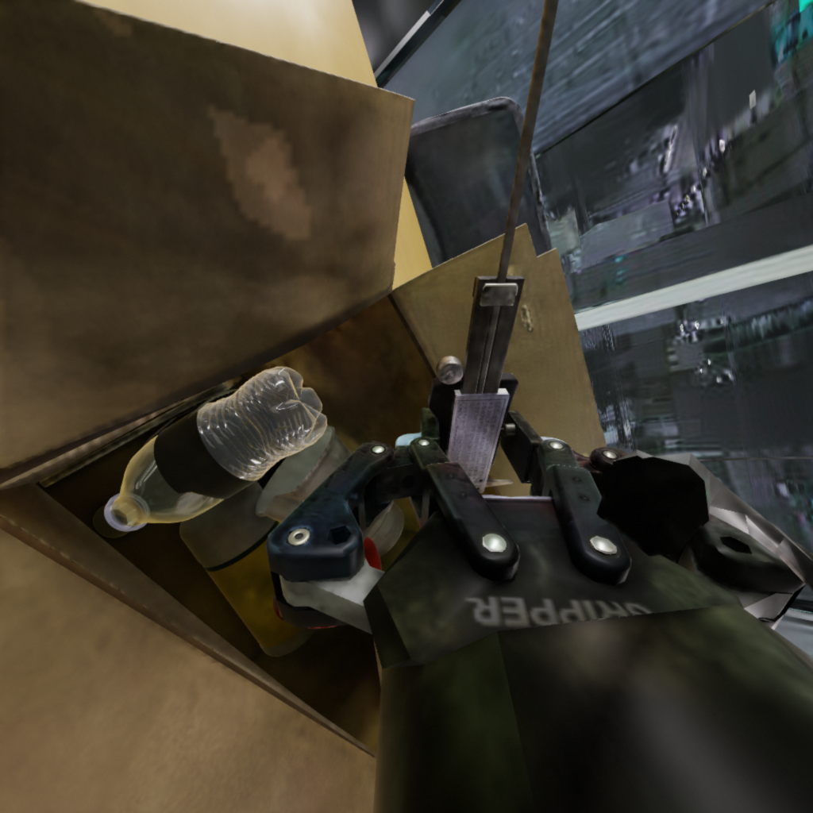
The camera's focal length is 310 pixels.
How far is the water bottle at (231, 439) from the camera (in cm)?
21.1
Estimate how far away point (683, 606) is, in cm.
6.6
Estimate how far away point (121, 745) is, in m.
0.07
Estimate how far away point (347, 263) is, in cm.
12.7
